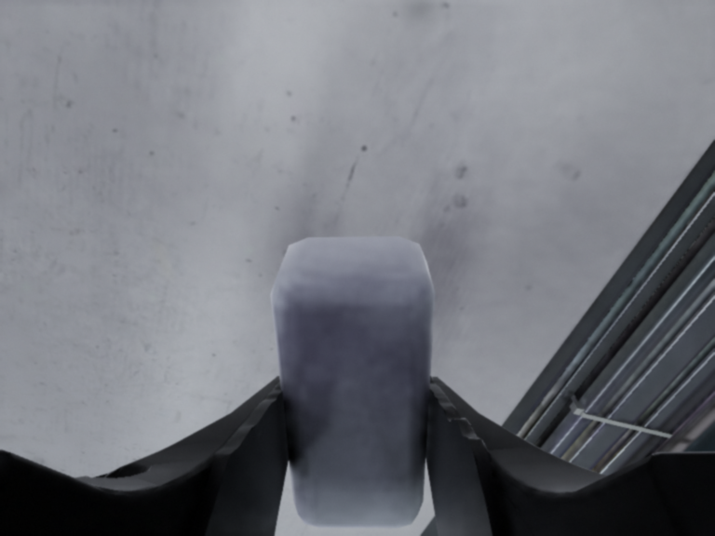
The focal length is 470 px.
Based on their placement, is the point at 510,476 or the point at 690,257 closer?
the point at 510,476

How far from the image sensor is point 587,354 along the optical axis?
0.31 metres

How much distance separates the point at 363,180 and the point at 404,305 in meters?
0.13

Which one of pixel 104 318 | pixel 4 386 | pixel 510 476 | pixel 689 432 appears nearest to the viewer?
pixel 510 476

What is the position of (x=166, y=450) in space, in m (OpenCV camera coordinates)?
(-0.034, 0.033, 0.084)

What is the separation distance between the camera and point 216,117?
8.34 inches

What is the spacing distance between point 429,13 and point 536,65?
2.05 inches

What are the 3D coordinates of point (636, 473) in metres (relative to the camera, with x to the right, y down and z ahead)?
(0.022, 0.016, 0.037)

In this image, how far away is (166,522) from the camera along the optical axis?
0.205 ft

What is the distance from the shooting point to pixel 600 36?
0.20 m

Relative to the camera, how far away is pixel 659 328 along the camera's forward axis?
0.28 m

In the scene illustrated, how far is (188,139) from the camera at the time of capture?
21.6cm

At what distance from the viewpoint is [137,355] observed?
282mm

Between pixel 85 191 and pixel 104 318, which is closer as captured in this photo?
pixel 85 191

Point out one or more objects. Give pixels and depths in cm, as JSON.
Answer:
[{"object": "whitish box", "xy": [336, 430], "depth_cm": 12.3}]

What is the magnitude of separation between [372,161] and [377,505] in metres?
0.15

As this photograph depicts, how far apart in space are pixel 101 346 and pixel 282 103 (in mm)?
182

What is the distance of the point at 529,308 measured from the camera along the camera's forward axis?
27.1 cm
